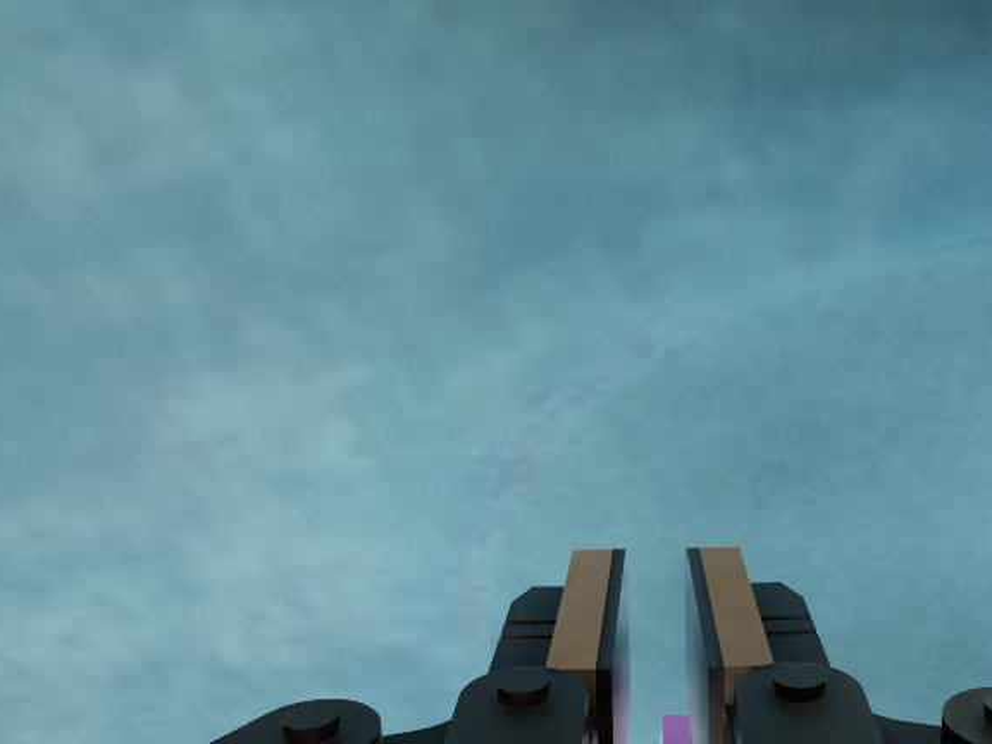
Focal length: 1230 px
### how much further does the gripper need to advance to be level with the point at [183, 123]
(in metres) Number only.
0.14

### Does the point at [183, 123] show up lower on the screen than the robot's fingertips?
no

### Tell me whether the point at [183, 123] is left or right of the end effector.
left

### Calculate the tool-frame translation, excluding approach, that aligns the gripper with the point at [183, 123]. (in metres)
0.11 to the left, 0.06 up

